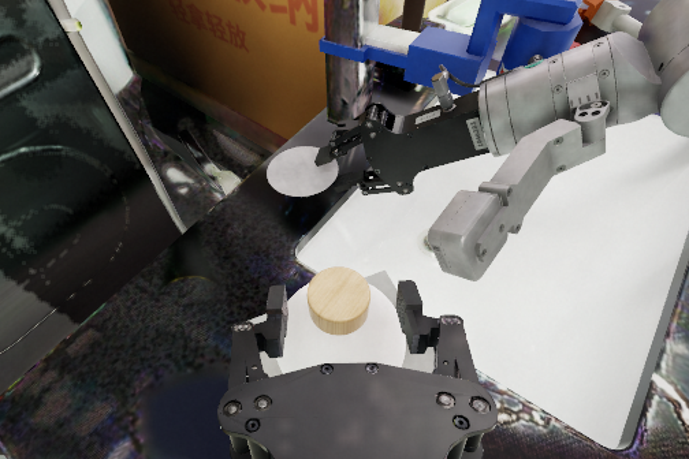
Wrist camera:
Operator: Within 2.6 cm, is the end effector aimed at the grey disc at (293, 182)? Return a boolean.
Robot: false
Operator: If you want to line up with the blue attachment at (550, 6), is it a left or a right move?
Robot: right
Operator: How big is the sideways gap from the hand to pixel (622, 350), and which way, in cm?
Robot: 27.2 cm right
